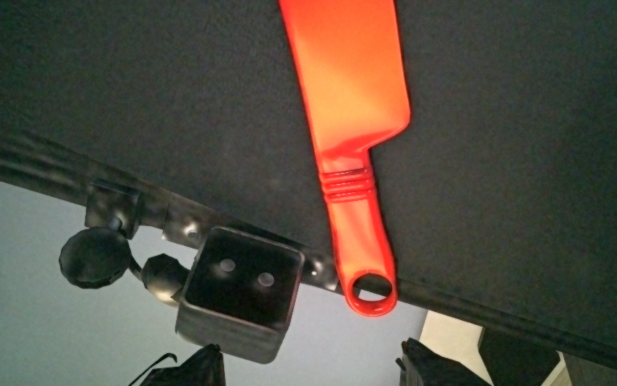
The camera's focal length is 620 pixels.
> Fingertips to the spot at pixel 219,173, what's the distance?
Measured at the fingertips, my distance to the spot at pixel 219,173 is 143 millimeters.
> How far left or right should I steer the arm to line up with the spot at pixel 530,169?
The horizontal offset in the image from the tool tip to the spot at pixel 530,169 is 88 millimeters right.
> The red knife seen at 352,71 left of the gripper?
no
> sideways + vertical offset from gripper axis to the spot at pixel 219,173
The in-plane displacement from the gripper axis to the spot at pixel 219,173 amounts to 38 millimeters left and 20 millimeters down.
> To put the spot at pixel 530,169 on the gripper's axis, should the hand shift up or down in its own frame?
For pointing at the spot at pixel 530,169, the required vertical shift in the gripper frame is down.
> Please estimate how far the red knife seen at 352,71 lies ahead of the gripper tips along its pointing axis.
Projected onto the approach axis, the distance from the fingertips to the red knife seen at 352,71 comes to 122 millimeters.
